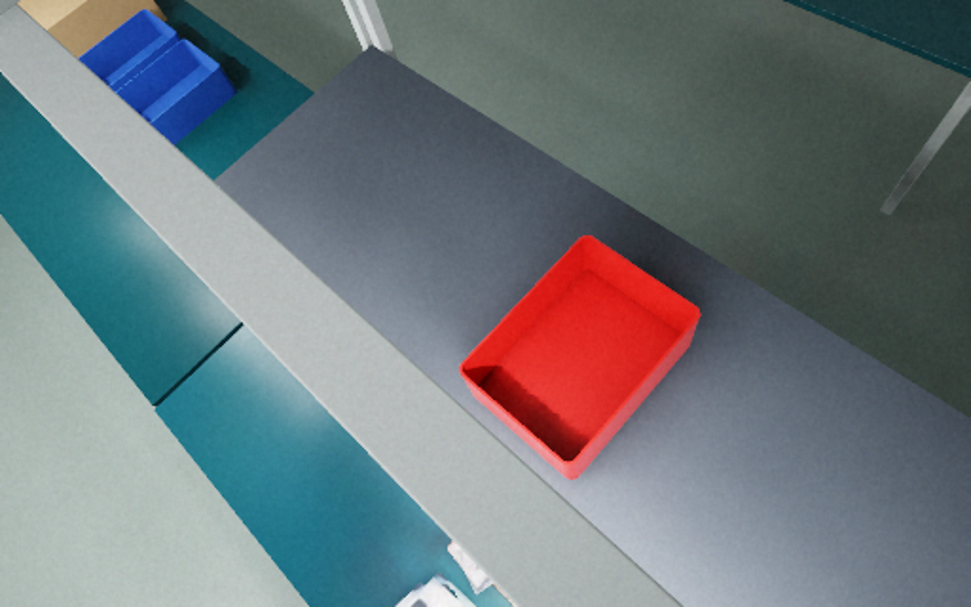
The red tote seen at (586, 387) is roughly 316mm across.
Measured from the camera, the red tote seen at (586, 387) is 997mm away.
